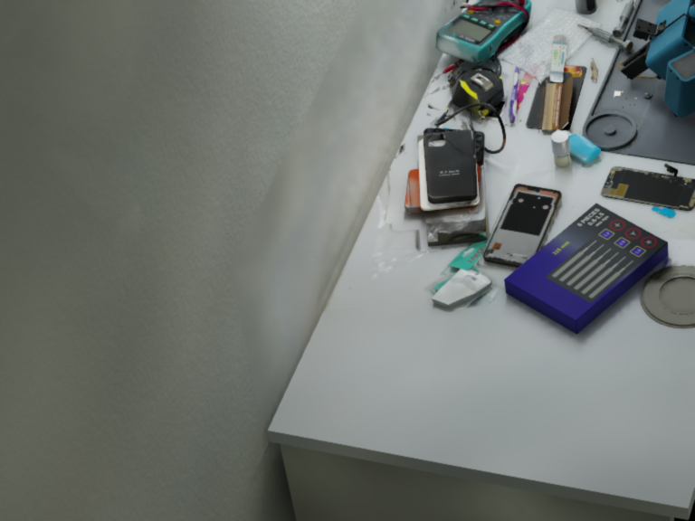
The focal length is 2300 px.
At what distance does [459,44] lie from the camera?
3727mm

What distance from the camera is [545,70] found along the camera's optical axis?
3.732m

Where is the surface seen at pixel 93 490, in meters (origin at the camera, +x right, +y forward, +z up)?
(-0.302, 2.735, -0.274)

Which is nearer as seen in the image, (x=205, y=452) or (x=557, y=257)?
(x=205, y=452)

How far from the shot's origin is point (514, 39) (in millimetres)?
3791

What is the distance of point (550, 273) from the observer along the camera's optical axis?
338.2 centimetres

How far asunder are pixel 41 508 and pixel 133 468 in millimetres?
256

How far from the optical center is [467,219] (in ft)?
11.527

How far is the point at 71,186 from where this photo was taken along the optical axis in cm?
255.4

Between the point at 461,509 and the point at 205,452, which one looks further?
the point at 461,509

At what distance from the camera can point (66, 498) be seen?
2.664m

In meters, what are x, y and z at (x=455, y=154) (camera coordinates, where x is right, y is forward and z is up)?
(0.168, 3.575, 0.165)

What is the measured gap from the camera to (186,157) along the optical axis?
286.1cm

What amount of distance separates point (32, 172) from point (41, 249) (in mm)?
95

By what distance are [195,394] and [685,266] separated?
2.667ft

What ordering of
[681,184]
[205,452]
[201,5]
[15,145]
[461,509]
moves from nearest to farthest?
[15,145], [201,5], [205,452], [461,509], [681,184]

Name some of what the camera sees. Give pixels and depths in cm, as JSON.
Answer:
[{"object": "bubble wrap bag", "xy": [532, 46], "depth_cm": 377.0}, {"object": "purple box", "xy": [560, 283], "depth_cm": 336.5}, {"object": "teal multimeter", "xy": [469, 45], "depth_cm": 371.8}, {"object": "dark phone case", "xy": [441, 167], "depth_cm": 355.6}, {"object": "white angular block", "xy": [454, 295], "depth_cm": 339.9}]

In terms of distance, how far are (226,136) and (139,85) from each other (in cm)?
30.2
